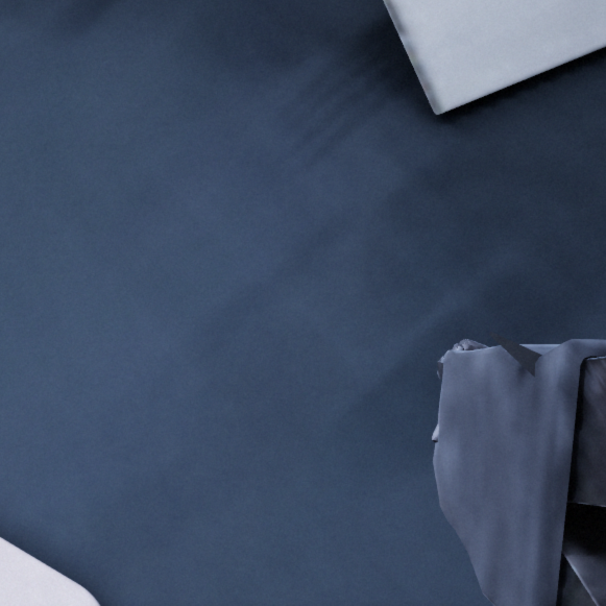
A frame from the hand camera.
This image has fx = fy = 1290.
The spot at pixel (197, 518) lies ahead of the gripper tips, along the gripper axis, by 118 millimetres.
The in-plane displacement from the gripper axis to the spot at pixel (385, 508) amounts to 51 millimetres right and 63 millimetres down.
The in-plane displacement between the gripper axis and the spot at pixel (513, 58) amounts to 82 millimetres right and 12 millimetres up.
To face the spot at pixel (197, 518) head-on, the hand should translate 17 millimetres right and 71 millimetres down.
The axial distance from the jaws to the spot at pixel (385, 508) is 106 millimetres.
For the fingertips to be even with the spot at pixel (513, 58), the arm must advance 156 millimetres.
